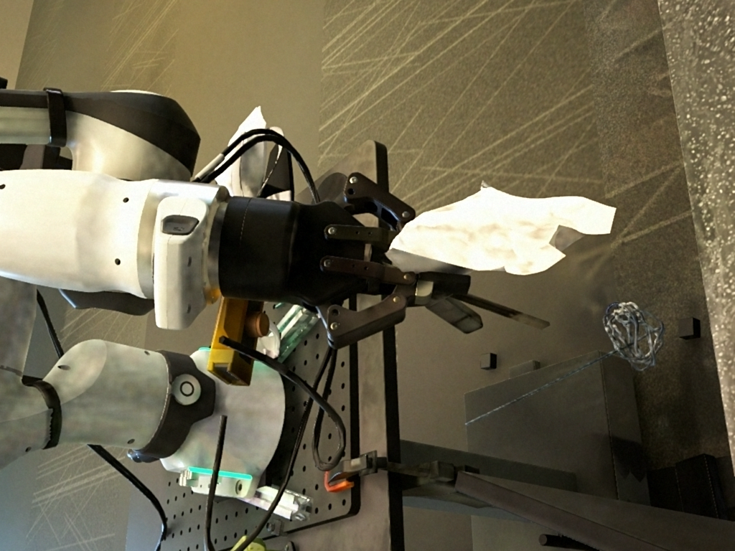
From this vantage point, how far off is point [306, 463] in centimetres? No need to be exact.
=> About 97 centimeters.
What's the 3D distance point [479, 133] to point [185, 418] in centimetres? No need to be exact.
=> About 136 centimeters.
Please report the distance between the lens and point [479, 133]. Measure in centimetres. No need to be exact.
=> About 210 centimeters.
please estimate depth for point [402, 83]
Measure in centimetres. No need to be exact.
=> About 245 centimeters.
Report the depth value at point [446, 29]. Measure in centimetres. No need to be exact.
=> About 234 centimeters.
